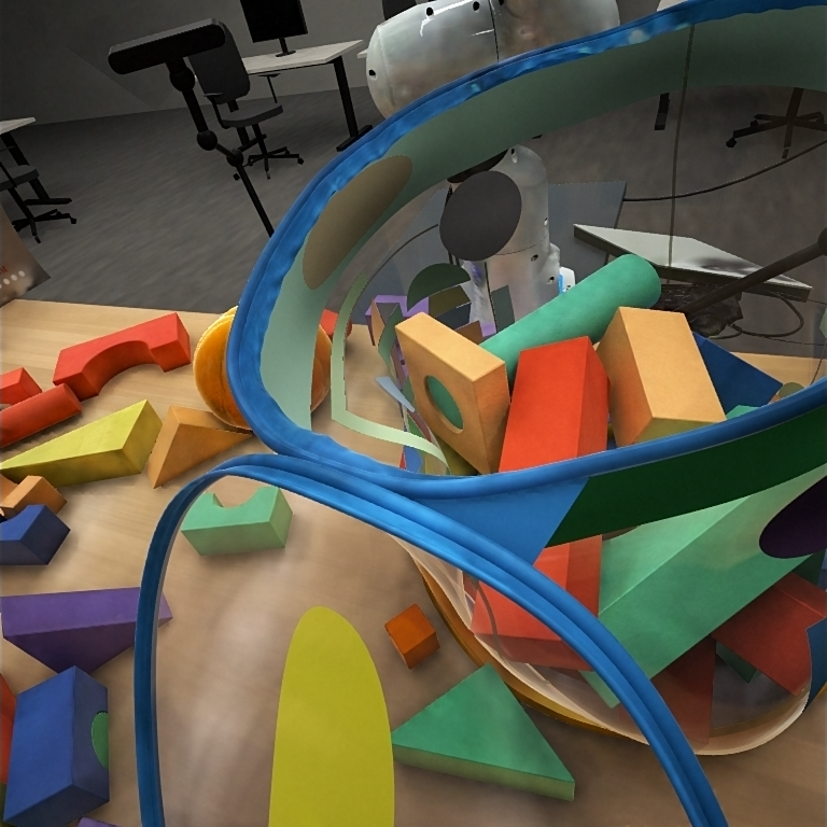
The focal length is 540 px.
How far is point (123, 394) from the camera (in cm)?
65.1
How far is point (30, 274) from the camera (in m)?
0.947
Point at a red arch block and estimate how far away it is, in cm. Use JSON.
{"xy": [100, 358], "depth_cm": 66.4}
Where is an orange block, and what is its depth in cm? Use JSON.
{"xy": [482, 444], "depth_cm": 28.0}
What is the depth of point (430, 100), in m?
0.283
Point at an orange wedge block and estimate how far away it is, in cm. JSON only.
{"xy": [185, 429], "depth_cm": 50.5}
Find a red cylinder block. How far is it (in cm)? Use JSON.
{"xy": [39, 419], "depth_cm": 60.7}
